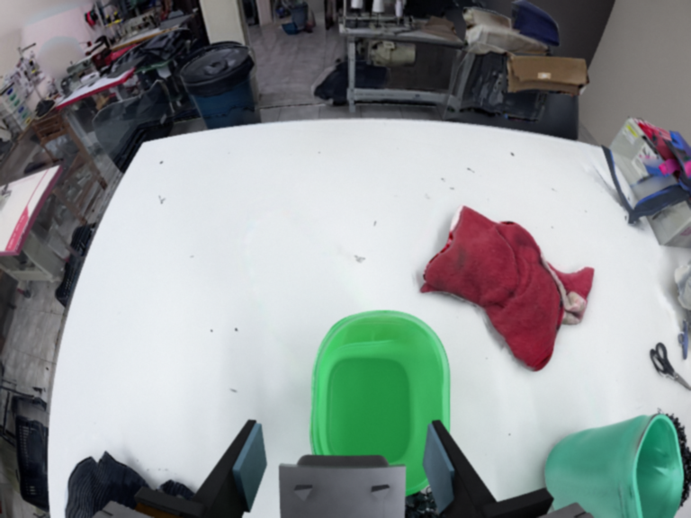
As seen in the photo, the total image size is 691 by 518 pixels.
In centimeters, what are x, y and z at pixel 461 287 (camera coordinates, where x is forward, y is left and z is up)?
(46.3, -18.5, -4.5)

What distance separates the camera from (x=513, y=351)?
16.41 inches

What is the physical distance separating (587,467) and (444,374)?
27.9 centimetres

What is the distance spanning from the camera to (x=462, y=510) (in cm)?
8.0

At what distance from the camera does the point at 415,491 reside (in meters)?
0.192

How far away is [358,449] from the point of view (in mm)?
361

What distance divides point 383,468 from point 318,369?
0.195m

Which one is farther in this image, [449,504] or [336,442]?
[336,442]

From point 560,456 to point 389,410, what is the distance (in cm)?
27.8

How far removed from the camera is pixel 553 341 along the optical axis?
414mm

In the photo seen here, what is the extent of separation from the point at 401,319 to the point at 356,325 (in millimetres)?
58

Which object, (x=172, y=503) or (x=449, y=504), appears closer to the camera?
(x=172, y=503)

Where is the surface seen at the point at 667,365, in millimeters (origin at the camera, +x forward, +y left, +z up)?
(367, -707, -234)

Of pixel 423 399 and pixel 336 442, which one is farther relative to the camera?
pixel 336 442

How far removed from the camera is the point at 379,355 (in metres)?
0.408

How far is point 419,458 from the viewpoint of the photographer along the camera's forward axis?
28.1cm

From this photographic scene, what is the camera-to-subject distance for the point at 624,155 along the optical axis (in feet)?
2.095
